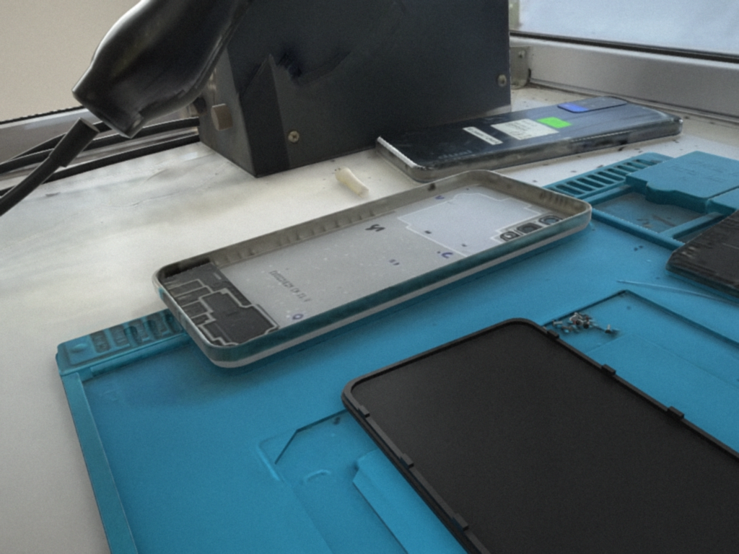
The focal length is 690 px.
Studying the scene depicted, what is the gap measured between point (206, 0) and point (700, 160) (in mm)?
240

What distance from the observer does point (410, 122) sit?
1.404 feet

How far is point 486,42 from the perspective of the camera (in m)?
0.434

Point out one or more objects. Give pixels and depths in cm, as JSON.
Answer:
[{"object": "black heat gun", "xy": [189, 43], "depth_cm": 29.3}, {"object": "dark blue phone", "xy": [480, 144], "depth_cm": 38.1}, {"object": "grey phone back cover", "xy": [315, 280], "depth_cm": 25.9}]

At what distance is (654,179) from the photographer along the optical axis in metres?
0.312

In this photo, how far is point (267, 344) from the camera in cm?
21.5

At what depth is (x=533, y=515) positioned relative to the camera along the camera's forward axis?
0.502 ft

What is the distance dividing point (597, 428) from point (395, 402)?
0.178 ft

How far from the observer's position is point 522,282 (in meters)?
0.253

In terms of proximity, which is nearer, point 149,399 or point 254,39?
point 149,399

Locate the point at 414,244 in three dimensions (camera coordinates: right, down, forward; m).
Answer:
(0.018, -0.013, 0.279)

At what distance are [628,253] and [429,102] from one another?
0.663 feet

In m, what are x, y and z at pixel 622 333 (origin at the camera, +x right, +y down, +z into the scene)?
(0.081, 0.018, 0.220)

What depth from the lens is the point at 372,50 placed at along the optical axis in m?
0.397

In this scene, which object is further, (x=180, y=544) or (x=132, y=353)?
(x=132, y=353)

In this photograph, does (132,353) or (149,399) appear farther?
(132,353)

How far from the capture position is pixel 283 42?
14.52 inches
